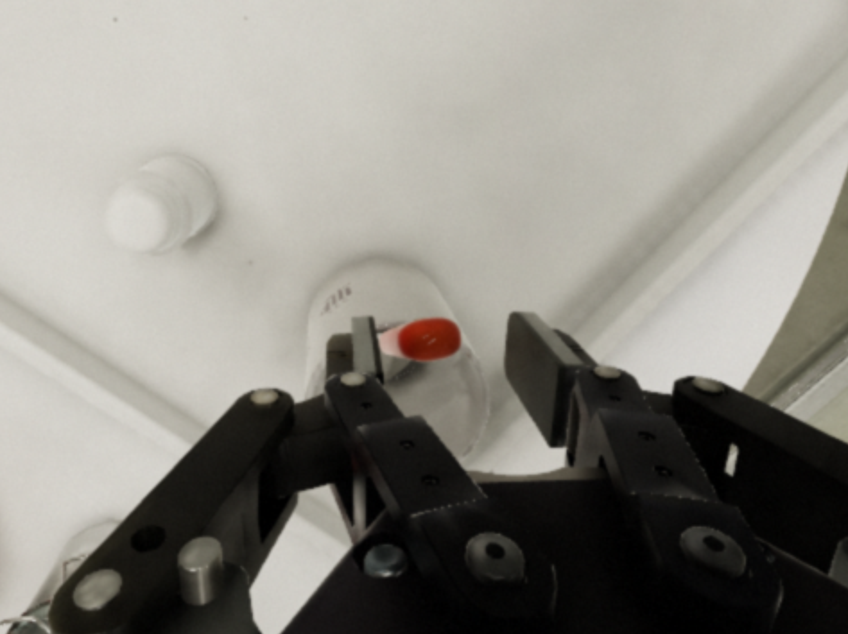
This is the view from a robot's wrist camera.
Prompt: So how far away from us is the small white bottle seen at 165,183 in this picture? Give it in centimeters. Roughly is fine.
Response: It's roughly 25 cm from the lens.

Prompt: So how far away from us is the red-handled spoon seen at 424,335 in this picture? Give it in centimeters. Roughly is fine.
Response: It's roughly 15 cm from the lens.

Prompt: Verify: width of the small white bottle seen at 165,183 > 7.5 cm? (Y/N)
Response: N.

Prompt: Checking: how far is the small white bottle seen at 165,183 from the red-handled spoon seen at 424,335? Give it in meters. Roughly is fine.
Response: About 0.15 m apart.

